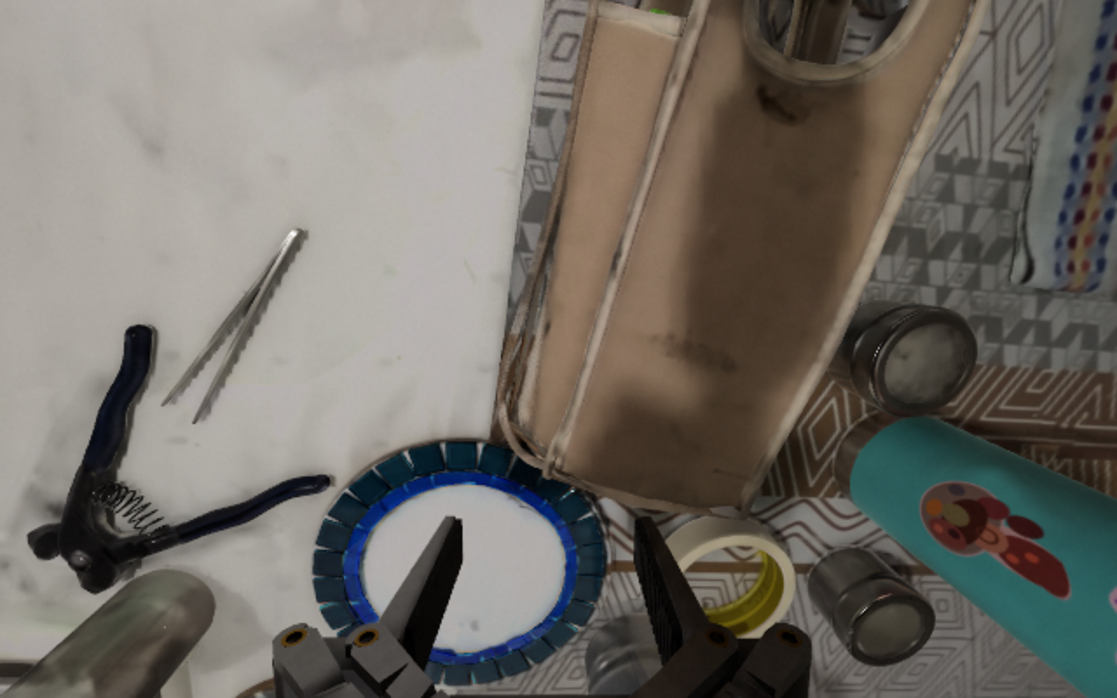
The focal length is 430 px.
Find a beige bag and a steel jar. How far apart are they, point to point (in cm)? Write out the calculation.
Beige bag: at (712, 325), depth ≈ 20.1 cm
Steel jar: at (864, 588), depth ≈ 29.5 cm
Gap across the image ≈ 22.2 cm
Depth gap = 29.5 − 20.1 = 9.4 cm
Total distance = √(gap across the image² + depth gap²) = √(22.2² + 9.4²) = 24.1 cm
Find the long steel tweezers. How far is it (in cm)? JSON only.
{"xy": [266, 280], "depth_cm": 23.8}
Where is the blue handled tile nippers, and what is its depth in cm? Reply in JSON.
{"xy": [79, 548], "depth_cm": 26.7}
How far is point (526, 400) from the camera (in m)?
0.236
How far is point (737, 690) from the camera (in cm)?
10.0
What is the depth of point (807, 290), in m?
0.197
